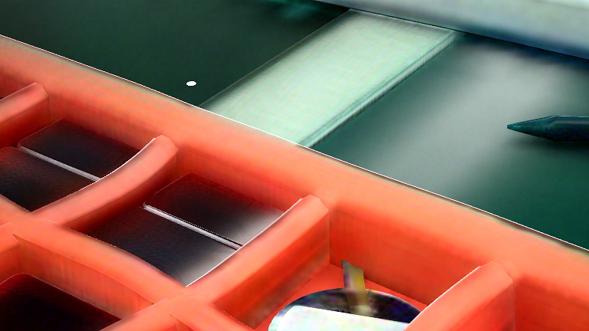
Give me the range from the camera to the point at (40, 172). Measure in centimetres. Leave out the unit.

40

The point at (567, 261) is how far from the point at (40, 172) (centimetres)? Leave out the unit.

16

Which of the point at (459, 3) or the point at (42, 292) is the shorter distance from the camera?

point at (42, 292)

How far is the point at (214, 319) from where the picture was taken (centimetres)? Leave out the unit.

31

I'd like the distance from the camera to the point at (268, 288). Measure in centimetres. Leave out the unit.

34

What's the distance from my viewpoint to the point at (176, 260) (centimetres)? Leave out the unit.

35

